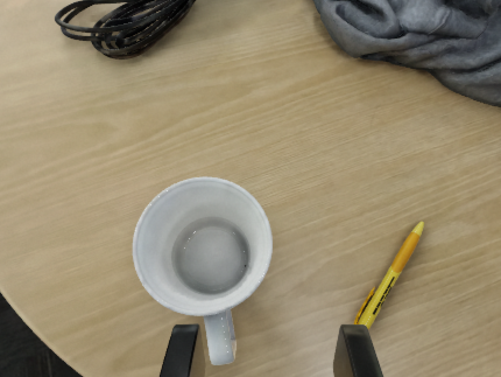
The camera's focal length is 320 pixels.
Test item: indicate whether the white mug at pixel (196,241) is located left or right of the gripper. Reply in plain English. To grasp the white mug at pixel (196,241), the jaws have to slide left.
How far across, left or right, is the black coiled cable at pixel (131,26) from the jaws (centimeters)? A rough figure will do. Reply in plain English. Measured sideways from the fingers, the position of the black coiled cable at pixel (131,26) is 14 cm to the left.
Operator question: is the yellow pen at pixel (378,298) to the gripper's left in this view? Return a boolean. false
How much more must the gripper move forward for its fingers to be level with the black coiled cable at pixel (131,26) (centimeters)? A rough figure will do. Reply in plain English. Along the gripper's pointing direction, the black coiled cable at pixel (131,26) lies ahead of the fingertips by 31 cm.
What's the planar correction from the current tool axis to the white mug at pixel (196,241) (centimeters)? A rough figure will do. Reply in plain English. The in-plane displacement from the gripper axis to the white mug at pixel (196,241) amounts to 6 cm to the left and 10 cm down.
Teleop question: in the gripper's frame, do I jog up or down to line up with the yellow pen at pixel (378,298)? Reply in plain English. For pointing at the yellow pen at pixel (378,298), the required vertical shift in the gripper frame is down.
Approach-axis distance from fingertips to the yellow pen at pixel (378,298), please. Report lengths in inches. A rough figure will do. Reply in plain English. For the fingertips to be even with the yellow pen at pixel (378,298), the arm must advance 6 in.
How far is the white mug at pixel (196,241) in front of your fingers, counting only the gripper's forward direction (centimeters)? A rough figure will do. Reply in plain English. The forward distance from the fingertips along the approach axis to the white mug at pixel (196,241) is 17 cm.
